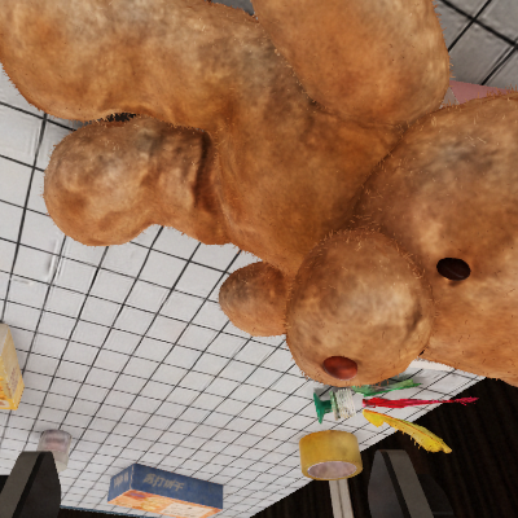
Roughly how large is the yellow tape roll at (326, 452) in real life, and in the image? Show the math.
True size ≈ 9.3 cm
Edges: (299, 455), (359, 455)
Size in pixels = 359 − 299 = 60 px
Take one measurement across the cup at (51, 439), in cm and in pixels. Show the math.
True size ≈ 4.8 cm
Edges: (40, 438), (71, 443)
Size in pixels = √((71 − 40)² + (443 − 438)²) = 31 px
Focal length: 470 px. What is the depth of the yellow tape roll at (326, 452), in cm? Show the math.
Depth = focal length × true size / size in pixels = 470 × 9.3 / 60 = 72.8 cm
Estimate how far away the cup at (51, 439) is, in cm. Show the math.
Depth = focal length × true size / size in pixels = 470 × 4.8 / 31 = 72.8 cm
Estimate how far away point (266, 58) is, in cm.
23.6
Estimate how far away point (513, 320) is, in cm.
18.5
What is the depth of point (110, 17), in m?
0.240
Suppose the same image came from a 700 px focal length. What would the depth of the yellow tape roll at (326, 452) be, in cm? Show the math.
Depth = focal length × true size / size in pixels = 700 × 9.3 / 60 = 108.5 cm
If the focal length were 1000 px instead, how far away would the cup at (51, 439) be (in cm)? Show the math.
Depth = focal length × true size / size in pixels = 1000 × 4.8 / 31 = 154.8 cm
